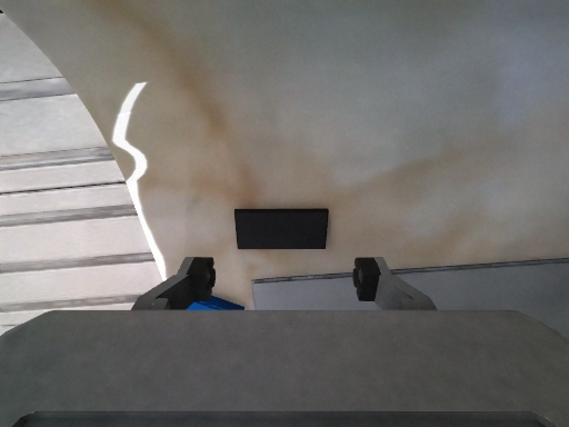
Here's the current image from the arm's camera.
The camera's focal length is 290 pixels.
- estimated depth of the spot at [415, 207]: 0.20 m
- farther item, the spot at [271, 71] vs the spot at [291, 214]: The spot at [291, 214]
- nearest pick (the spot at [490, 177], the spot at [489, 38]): The spot at [489, 38]
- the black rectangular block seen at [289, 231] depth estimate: 0.20 m
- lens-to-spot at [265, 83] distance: 0.16 m
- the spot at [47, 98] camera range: 0.17 m
